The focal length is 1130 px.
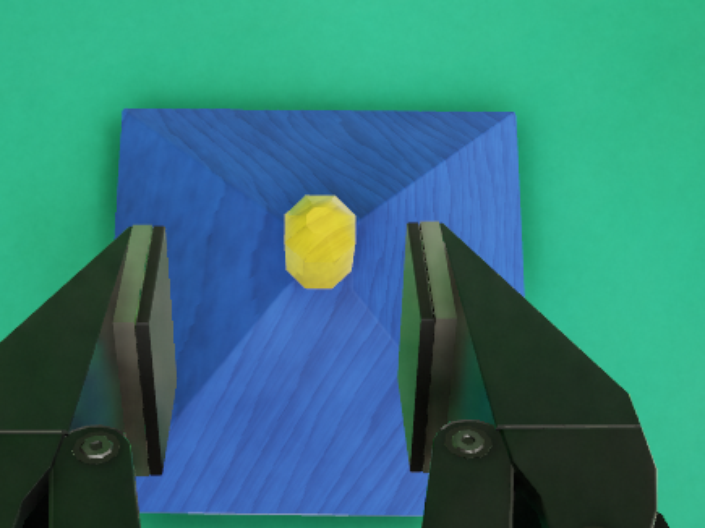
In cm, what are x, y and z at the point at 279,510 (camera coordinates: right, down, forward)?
(-1.6, 5.4, 24.9)

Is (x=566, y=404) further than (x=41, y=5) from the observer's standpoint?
No

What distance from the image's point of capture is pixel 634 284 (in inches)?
10.74

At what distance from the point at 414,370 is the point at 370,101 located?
14.9cm

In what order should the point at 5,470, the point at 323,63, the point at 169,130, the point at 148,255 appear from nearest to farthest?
the point at 5,470
the point at 148,255
the point at 169,130
the point at 323,63

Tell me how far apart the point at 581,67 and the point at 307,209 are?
0.112 metres

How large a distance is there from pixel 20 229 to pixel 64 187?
0.58 inches

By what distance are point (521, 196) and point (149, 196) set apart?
89mm

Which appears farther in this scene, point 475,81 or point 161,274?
point 475,81

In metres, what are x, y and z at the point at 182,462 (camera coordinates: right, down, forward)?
(-0.036, 0.043, 0.243)

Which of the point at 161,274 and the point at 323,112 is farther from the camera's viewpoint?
the point at 323,112

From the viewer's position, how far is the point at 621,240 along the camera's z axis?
0.276 metres

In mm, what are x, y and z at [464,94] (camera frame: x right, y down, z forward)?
(28, -42, 284)

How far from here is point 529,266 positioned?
0.273 metres

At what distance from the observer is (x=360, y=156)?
10.05 inches

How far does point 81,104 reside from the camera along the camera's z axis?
0.919 feet

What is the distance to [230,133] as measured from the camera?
0.264 m

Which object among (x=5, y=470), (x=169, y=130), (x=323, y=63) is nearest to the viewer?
(x=5, y=470)

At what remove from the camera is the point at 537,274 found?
0.894ft

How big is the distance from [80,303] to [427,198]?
12.6 cm

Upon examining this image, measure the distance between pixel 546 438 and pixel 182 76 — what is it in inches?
7.63

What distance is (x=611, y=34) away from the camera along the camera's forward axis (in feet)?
0.953

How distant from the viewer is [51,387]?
116mm
